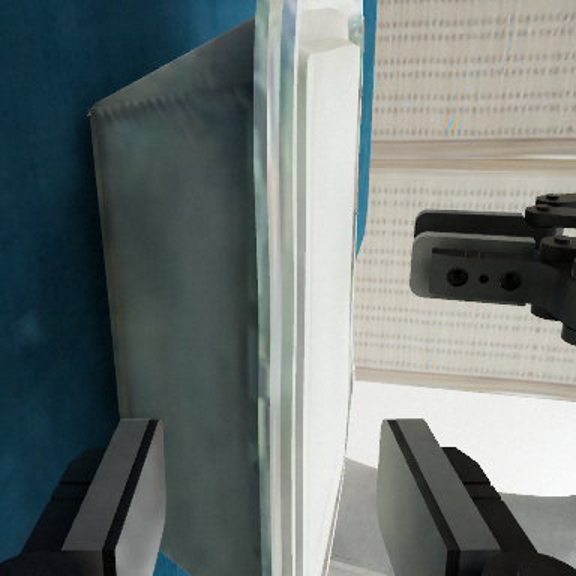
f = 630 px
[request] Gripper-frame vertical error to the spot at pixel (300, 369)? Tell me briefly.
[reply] That's 1.3 cm up, gripper frame.
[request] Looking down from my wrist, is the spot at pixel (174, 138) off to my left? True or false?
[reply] True.
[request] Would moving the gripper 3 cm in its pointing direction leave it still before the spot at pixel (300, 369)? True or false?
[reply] False.
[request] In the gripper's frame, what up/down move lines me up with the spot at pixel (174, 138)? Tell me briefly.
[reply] Shift 5.7 cm up.
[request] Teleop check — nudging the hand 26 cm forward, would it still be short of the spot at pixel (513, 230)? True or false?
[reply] False.
